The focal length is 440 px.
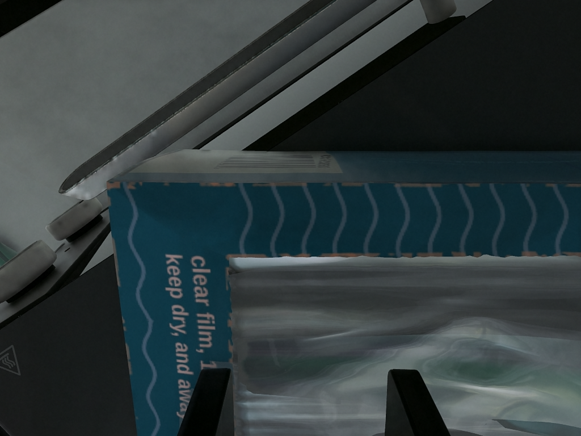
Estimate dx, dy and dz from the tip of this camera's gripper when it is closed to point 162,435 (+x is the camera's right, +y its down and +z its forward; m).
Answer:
(-0.043, 0.022, 0.026)

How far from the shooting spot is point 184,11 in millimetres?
365

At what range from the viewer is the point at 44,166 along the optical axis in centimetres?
39.7

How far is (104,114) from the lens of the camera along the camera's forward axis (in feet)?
1.26

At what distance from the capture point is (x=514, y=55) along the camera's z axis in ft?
0.58

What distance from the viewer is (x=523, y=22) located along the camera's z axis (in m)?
0.17

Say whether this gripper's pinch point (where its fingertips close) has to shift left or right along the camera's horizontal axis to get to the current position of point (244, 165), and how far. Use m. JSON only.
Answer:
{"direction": "left", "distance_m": 0.019}

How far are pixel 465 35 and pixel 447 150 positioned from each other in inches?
1.81

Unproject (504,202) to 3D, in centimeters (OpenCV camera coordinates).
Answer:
(5.5, -0.4, 11.3)

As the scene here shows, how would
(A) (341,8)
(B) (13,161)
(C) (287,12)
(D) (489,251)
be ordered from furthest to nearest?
1. (B) (13,161)
2. (C) (287,12)
3. (A) (341,8)
4. (D) (489,251)

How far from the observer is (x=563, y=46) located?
17.7 cm

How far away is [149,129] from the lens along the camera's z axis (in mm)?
181

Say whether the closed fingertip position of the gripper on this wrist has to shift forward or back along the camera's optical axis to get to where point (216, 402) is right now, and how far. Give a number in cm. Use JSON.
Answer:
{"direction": "back", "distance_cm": 1.8}

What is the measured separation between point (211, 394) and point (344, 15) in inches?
5.78

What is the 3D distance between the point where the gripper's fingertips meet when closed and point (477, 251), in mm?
56

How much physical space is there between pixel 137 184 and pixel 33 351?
0.15 m

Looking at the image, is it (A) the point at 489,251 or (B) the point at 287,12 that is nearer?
(A) the point at 489,251

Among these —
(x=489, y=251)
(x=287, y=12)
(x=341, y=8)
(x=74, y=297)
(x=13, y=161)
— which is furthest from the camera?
(x=13, y=161)

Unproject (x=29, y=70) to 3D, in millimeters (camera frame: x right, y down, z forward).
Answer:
(-223, -126, 377)

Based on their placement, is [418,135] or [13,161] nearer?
[418,135]

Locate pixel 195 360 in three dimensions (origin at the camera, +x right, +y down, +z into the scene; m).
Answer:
(-0.027, 0.040, 0.124)

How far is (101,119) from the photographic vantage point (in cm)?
38.6

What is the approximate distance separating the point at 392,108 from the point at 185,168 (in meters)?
0.10

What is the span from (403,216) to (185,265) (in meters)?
0.06

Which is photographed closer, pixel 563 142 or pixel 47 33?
pixel 563 142

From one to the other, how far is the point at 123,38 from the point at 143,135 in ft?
0.78

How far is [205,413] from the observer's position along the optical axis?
0.09 meters
